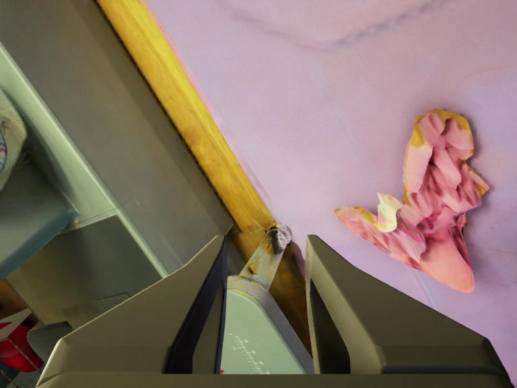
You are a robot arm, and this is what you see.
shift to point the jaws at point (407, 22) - right: 80 mm / up: 42 mm
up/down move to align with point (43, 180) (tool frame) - down: 49 mm
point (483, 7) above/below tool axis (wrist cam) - up: 52 mm
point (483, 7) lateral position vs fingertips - right: 114 mm
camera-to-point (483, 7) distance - 246 mm
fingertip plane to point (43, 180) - 139 mm
